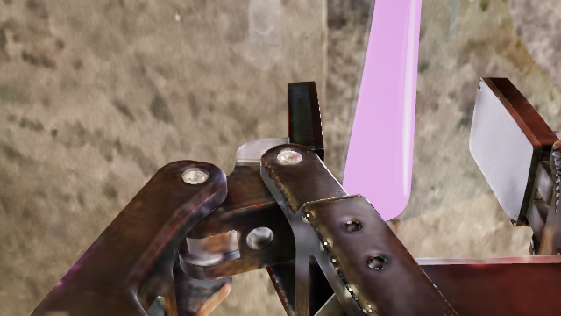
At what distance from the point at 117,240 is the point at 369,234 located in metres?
0.040

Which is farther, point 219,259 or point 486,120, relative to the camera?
point 486,120

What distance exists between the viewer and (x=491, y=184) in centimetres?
15.5

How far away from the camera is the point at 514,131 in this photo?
0.462 ft

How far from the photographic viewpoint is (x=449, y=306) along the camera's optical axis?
0.263 feet

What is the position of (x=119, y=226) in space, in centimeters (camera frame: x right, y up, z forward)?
(-2.6, -1.1, 10.3)

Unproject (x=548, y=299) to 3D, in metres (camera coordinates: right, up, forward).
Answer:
(0.038, -0.020, 0.090)

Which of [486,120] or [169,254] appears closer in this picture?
[169,254]

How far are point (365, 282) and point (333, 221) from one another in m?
0.014

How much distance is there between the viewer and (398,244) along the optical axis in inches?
3.59

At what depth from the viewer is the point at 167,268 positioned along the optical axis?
0.102m

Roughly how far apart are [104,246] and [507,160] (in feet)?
0.309

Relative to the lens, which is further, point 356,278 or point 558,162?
point 558,162

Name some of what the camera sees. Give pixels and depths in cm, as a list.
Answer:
- purple utensil [379, 182]: 20.1 cm

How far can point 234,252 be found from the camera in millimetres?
123

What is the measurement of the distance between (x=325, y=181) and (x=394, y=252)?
27mm

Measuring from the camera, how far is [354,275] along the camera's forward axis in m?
0.086

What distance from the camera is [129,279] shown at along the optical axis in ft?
0.302
